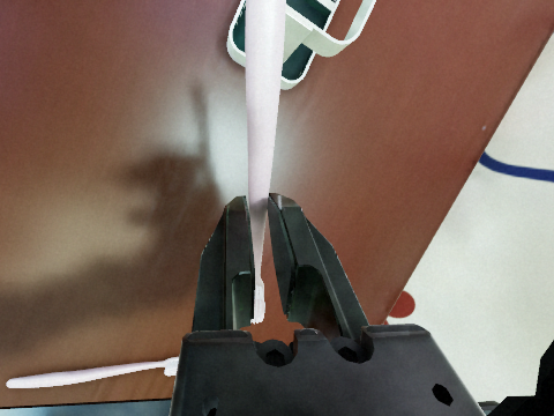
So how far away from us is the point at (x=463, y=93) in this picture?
around 310 mm

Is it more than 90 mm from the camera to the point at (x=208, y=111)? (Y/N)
Y

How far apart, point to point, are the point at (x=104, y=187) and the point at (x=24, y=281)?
around 122 mm

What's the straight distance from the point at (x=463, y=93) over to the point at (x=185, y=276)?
around 395 mm

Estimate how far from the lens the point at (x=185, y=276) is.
around 240 mm

